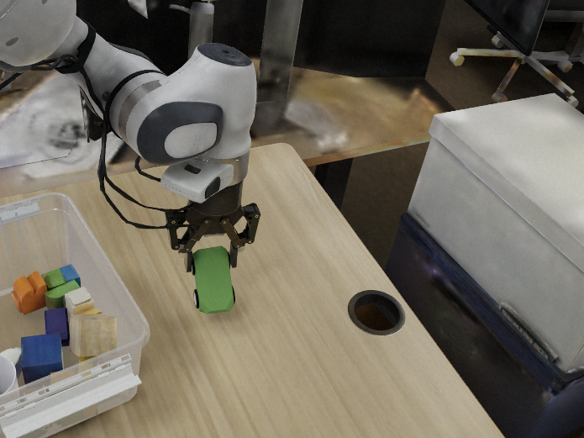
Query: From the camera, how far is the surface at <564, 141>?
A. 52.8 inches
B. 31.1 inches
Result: A. 52.8 inches
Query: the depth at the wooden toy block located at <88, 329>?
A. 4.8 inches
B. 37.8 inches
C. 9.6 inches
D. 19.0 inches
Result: B. 37.8 inches
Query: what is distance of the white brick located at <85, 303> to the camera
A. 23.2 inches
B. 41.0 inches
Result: B. 41.0 inches
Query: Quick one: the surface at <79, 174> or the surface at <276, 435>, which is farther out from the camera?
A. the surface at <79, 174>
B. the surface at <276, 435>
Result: A. the surface at <79, 174>
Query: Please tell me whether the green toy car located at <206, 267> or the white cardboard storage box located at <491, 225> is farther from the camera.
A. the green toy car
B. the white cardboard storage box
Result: B. the white cardboard storage box
